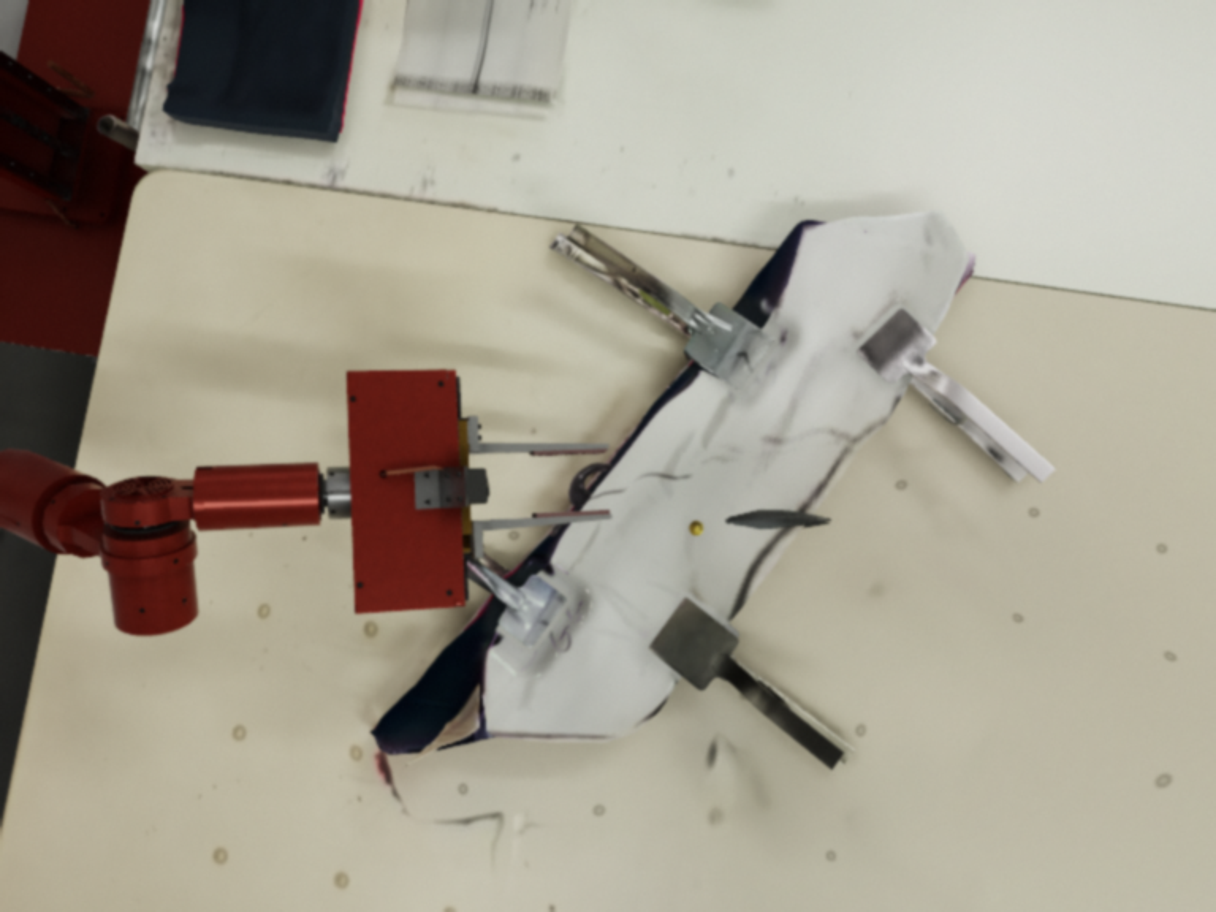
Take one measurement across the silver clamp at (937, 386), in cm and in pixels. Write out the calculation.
Real span ≈ 17.4 cm
Edge pixels: (878, 327), (1025, 474)
Apparent span = sqrt((1025 - 878)^2 + (474 - 327)^2) = 208 px
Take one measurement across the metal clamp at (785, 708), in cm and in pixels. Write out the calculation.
Real span ≈ 18.6 cm
Edge pixels: (666, 622), (850, 756)
Apparent span = sqrt((850 - 666)^2 + (756 - 622)^2) = 228 px
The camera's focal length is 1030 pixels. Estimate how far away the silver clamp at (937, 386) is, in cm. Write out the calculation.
Distance from the camera = focal length * real span / apparent span = 1030 * 17.4 / 208 = 86.2 cm
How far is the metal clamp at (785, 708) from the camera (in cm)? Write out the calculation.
Distance from the camera = focal length * real span / apparent span = 1030 * 18.6 / 228 = 84.0 cm
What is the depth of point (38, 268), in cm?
154.5
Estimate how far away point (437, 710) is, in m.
0.838
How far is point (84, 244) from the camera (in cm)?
154.1
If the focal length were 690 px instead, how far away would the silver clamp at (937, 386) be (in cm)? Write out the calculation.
Distance from the camera = focal length * real span / apparent span = 690 * 17.4 / 208 = 57.7 cm
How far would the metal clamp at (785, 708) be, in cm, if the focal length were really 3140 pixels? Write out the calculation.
Distance from the camera = focal length * real span / apparent span = 3140 * 18.6 / 228 = 256.2 cm
